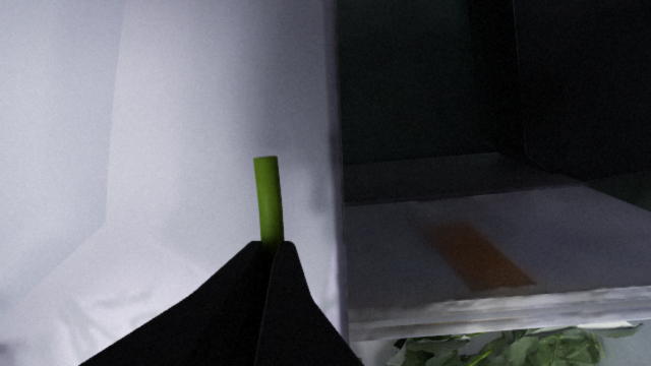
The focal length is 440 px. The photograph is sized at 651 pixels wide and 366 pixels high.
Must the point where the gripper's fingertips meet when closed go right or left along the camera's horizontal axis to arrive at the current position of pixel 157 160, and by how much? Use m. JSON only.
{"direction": "left", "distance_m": 0.040}

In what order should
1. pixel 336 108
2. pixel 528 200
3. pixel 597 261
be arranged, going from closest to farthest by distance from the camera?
pixel 336 108 → pixel 597 261 → pixel 528 200

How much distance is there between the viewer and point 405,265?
43.4cm

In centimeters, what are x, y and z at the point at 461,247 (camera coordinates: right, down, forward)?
(14.3, 6.8, 46.5)

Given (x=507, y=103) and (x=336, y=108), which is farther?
(x=507, y=103)

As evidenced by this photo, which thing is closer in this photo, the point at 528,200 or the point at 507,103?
the point at 528,200

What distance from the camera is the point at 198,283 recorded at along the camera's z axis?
0.150 m

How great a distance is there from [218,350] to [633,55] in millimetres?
814

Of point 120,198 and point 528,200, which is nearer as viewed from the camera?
point 120,198

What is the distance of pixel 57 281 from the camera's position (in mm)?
150

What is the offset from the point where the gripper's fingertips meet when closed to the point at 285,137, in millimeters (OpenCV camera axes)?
(1, -34, 26)

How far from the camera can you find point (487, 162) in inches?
33.87

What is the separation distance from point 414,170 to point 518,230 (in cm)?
36.2

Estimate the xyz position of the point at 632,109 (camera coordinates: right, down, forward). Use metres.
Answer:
(0.485, -0.117, 0.696)

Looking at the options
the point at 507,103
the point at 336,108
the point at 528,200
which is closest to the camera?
the point at 336,108

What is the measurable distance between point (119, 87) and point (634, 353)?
645 mm

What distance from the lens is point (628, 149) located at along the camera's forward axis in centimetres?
71.0

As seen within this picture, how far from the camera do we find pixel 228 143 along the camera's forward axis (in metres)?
0.139

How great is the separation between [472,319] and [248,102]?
0.953 ft

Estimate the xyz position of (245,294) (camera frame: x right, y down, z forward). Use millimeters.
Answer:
(-16, 22, 88)

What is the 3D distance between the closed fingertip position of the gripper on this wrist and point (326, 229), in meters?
0.035

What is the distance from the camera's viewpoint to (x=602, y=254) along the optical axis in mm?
416

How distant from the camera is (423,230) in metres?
0.526

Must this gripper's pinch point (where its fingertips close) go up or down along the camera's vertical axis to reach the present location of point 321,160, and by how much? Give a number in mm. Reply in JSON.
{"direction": "up", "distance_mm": 27}

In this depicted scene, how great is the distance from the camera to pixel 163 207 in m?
0.144

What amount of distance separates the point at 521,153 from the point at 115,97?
70.5cm
